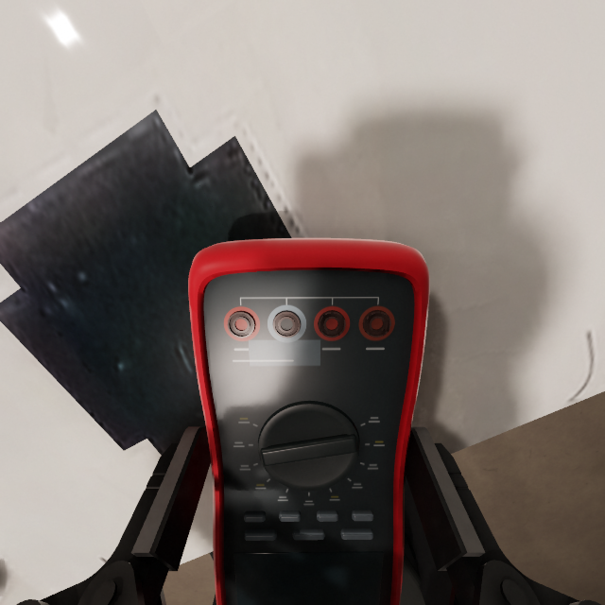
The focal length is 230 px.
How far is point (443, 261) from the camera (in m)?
0.113
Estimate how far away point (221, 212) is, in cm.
10.7
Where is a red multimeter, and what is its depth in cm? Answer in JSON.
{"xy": [325, 513], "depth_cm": 9.6}
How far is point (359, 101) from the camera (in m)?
0.097
